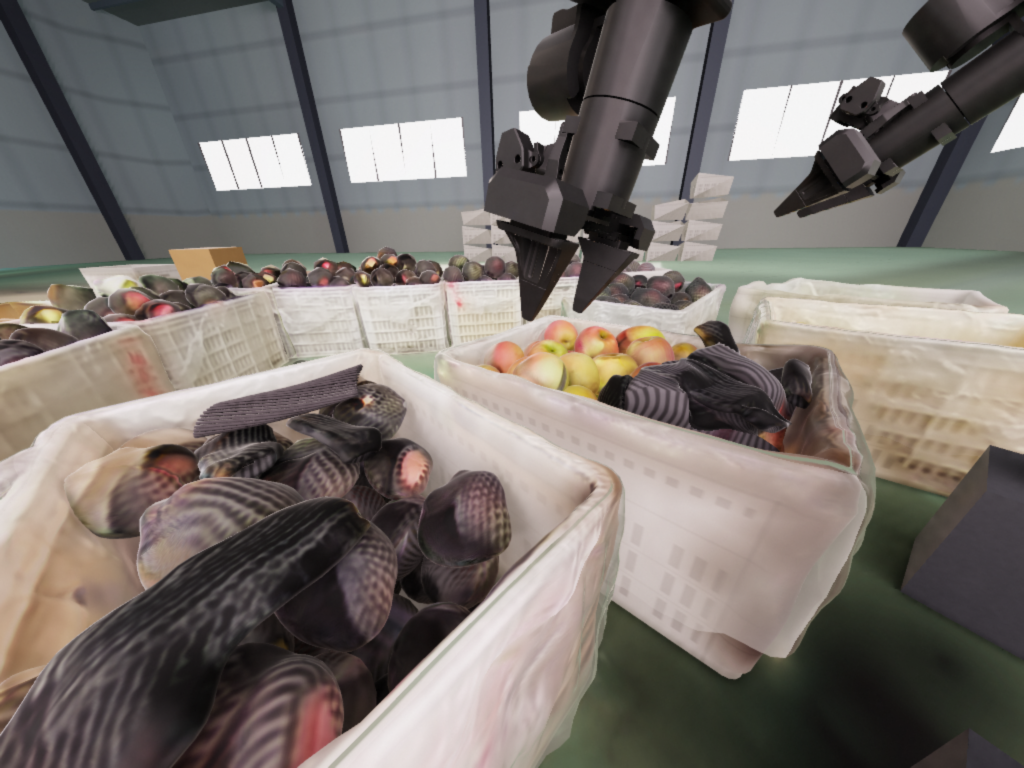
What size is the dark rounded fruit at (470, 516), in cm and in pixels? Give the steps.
Real size ≈ 8.4 cm
Endpoints: (418, 528), (507, 508)
Size in pixels = √((507 - 418)² + (528 - 508)²) = 91 px
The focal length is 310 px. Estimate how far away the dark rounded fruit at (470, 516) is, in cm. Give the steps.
Depth = focal length × real size / size in pixels = 310 × 8.4 / 91 = 28.6 cm
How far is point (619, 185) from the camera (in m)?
0.23
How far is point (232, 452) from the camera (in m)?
0.32
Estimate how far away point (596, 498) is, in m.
0.23
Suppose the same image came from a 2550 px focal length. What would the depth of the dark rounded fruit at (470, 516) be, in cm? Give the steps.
Depth = focal length × real size / size in pixels = 2550 × 8.4 / 91 = 235.4 cm
